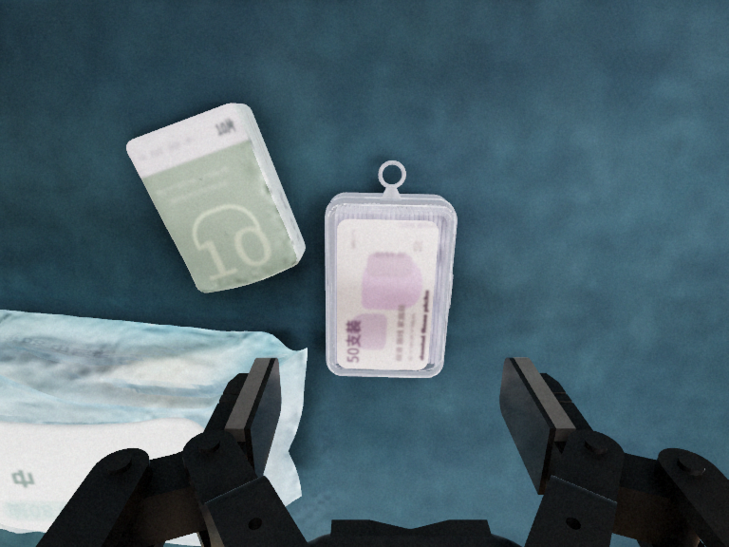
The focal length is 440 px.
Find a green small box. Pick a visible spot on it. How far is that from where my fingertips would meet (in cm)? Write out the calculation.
Where the fingertips would meet: pixel (390, 376), depth ≈ 15.3 cm
Green small box: pixel (227, 175), depth ≈ 18.3 cm
Ahead = object depth − fingertip depth = 18.3 − 15.3 = 3.0 cm
Right of the fingertips ≈ -6.6 cm
Down from the fingertips ≈ -7.6 cm
Total distance = √(ahead² + right² + down²) = √(3.0² + (-6.6)² + (-7.6)²) = 10.5 cm
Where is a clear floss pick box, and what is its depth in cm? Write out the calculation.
Pixel: (411, 262)
Opposite edges: (325, 267), (452, 270)
Size in pixels = √((452 − 325)² + (270 − 267)²) = 127 px
Real size ≈ 5.6 cm
Depth = focal length × real size / size in pixels = 440 × 5.6 / 127 = 19.4 cm
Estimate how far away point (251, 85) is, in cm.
19.4
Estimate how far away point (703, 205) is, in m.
0.211
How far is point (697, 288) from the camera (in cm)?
22.5
